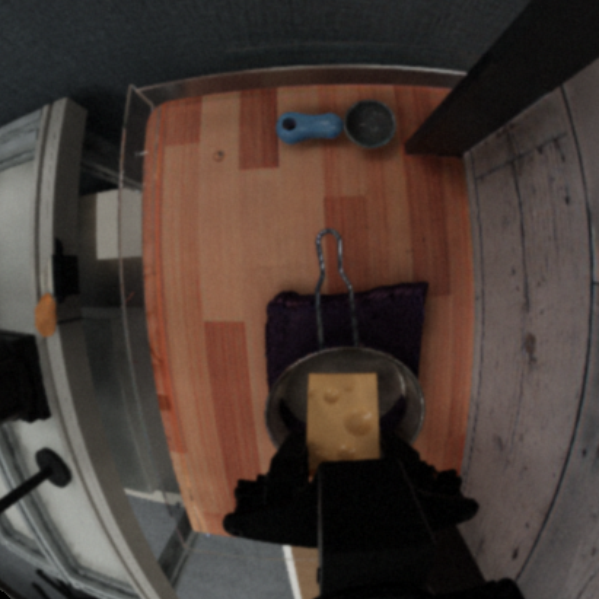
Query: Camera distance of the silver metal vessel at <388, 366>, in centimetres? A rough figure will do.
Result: 21cm
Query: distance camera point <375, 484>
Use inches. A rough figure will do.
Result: 3in
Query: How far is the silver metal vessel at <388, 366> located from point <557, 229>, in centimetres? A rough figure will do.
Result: 14cm
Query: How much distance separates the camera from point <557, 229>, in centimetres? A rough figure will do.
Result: 12cm
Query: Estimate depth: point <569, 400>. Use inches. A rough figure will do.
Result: 4in
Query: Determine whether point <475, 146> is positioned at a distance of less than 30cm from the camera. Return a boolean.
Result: true
